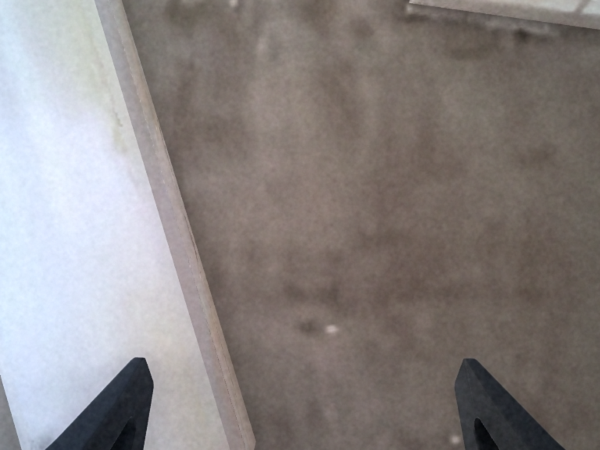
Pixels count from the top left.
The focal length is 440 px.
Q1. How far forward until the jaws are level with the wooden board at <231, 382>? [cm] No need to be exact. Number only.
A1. 4

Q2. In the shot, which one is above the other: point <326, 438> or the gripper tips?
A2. the gripper tips

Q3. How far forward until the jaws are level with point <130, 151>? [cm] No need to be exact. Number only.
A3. 8

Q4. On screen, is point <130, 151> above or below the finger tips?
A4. above

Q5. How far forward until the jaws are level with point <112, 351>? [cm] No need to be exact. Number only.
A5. 3

